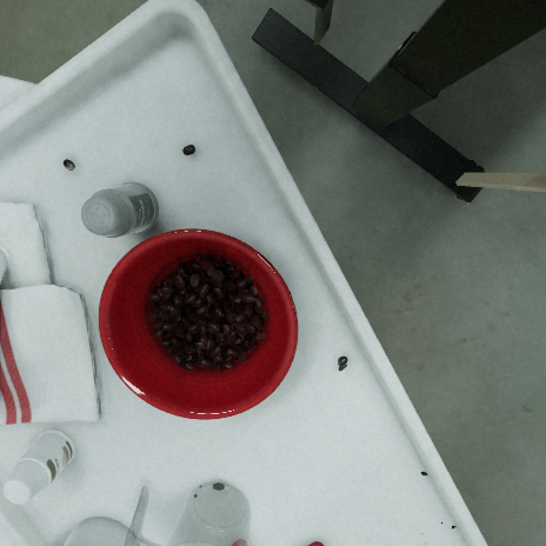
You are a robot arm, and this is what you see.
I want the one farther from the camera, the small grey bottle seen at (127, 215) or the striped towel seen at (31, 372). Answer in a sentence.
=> The more distant is the striped towel.
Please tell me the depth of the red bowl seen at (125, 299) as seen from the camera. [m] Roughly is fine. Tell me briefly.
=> Looks like 0.35 meters.
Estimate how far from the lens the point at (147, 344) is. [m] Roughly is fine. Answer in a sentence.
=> Its depth is about 0.38 meters.
